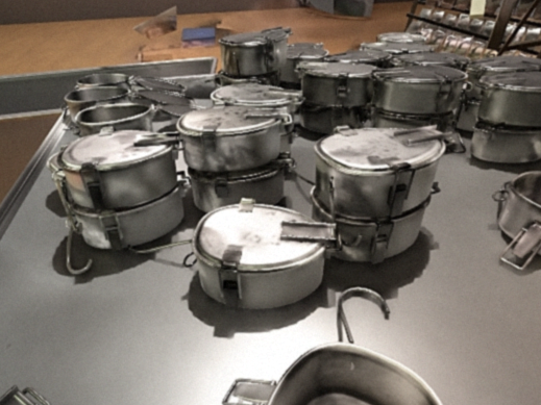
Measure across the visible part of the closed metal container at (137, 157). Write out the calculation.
True span ≈ 18.1 cm
Edge pixels: (59, 195), (180, 137)
Apparent span = √((180 - 59)² + (195 - 137)²) = 134 px
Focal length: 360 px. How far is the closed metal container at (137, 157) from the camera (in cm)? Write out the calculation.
Distance from the camera = focal length × true span / apparent span = 360 × 18.1 / 134 = 48.6 cm
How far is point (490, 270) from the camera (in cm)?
43.9
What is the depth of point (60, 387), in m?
0.344
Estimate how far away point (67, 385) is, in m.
0.346
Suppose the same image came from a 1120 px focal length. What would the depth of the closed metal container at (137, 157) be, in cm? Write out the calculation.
Distance from the camera = focal length × true span / apparent span = 1120 × 18.1 / 134 = 151.3 cm
